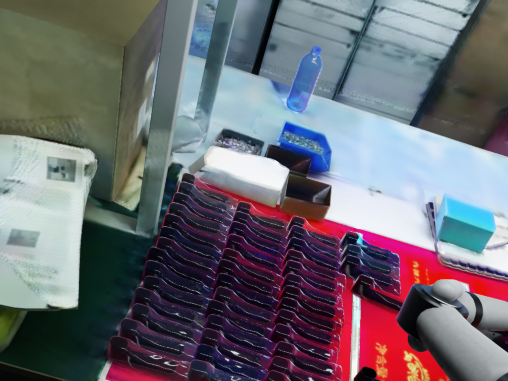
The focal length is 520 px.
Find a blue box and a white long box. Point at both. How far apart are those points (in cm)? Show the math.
Blue box: at (475, 231), depth ≈ 143.2 cm
White long box: at (266, 174), depth ≈ 139.5 cm
Difference in the image plane ≈ 60.1 cm
Depth difference = 143.2 - 139.5 = 3.7 cm
Distance = sqrt(difference in the image plane^2 + depth difference^2) = sqrt(60.1^2 + 3.7^2) = 60.2 cm
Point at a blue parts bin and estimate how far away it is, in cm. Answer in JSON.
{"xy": [318, 165], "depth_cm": 156.2}
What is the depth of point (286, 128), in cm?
162.3
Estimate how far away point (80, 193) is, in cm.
108.1
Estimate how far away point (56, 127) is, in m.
1.165
